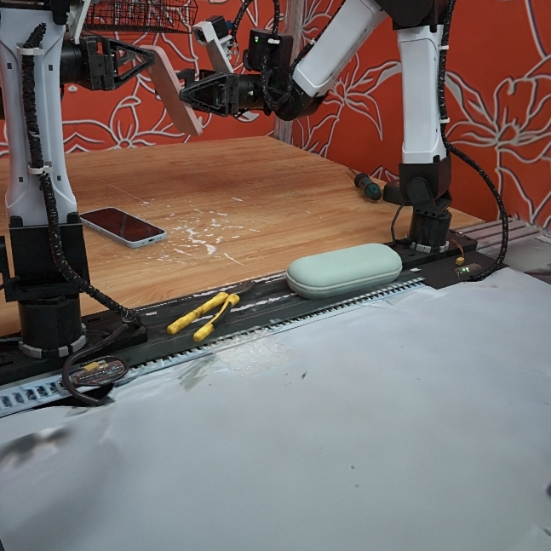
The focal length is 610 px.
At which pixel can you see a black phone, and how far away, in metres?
[119,220], 0.996 metres

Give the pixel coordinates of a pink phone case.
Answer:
[167,77]

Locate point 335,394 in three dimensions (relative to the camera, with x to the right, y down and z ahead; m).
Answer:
(0.063, 0.125, 0.637)

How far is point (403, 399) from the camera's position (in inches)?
25.17

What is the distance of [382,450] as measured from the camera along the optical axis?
0.56m

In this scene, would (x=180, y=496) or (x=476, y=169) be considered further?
(x=476, y=169)

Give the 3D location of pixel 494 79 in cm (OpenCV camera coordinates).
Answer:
(42.6, -38.1, 119.2)

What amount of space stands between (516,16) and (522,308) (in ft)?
1.97

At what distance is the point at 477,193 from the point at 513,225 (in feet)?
0.42

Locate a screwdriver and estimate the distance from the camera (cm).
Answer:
[370, 185], 122.2 cm

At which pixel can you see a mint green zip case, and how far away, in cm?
(372,266), 85.2 cm

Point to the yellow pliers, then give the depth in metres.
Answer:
(236, 291), 0.807 metres

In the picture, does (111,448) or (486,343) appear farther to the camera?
(486,343)

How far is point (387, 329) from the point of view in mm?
770

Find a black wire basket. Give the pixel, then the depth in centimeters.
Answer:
(128,29), 124.7 centimeters

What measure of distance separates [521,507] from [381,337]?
275mm

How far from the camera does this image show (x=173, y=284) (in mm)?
829

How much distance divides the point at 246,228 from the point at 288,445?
1.768 ft

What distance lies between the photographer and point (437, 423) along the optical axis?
23.95 inches

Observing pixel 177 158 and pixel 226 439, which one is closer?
pixel 226 439

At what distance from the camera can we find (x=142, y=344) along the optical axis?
688 millimetres

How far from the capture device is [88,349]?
25.14 inches

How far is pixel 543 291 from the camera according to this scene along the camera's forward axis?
0.91 m
